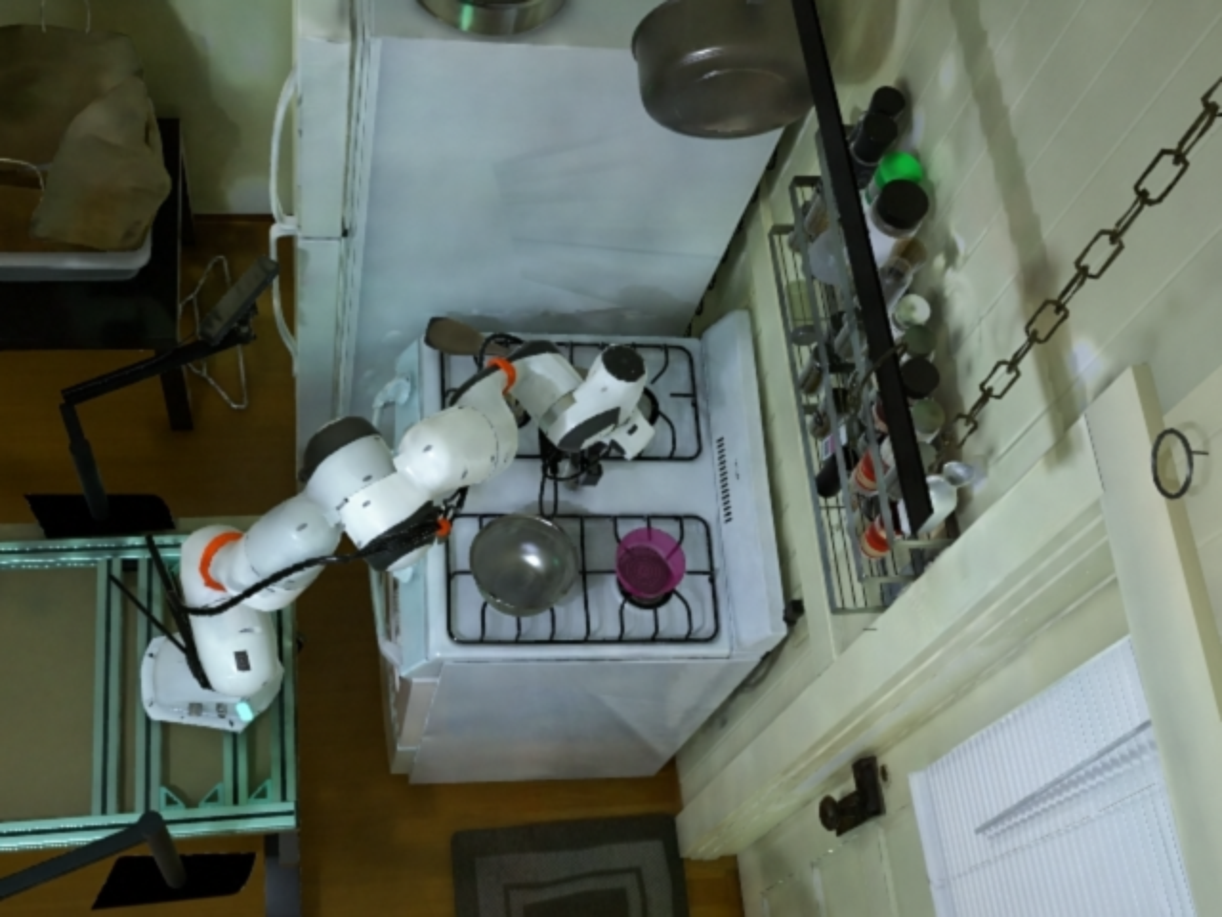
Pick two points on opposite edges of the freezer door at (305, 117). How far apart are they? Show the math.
Real size ≈ 10.6 cm
Edge pixels: (274, 116), (347, 119)
Size in the image = sqrt((347 - 274)^2 + (119 - 116)^2) = 73 px
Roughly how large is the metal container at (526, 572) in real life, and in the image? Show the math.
Real size ≈ 17.6 cm
Edge pixels: (484, 599), (559, 525)
Size in the image = sqrt((559 - 484)^2 + (599 - 525)^2) = 105 px
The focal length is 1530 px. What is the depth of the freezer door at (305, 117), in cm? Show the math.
Depth = focal length * real size / size in the image = 1530 * 10.6 / 73 = 222.2 cm
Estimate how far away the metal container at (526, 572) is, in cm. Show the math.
Depth = focal length * real size / size in the image = 1530 * 17.6 / 105 = 256.5 cm
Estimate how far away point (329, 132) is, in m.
2.24
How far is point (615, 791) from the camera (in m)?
3.38
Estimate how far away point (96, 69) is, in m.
2.89
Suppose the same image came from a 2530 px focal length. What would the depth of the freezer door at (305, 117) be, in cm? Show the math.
Depth = focal length * real size / size in the image = 2530 * 10.6 / 73 = 367.4 cm
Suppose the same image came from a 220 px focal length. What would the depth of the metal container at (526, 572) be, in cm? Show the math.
Depth = focal length * real size / size in the image = 220 * 17.6 / 105 = 36.9 cm
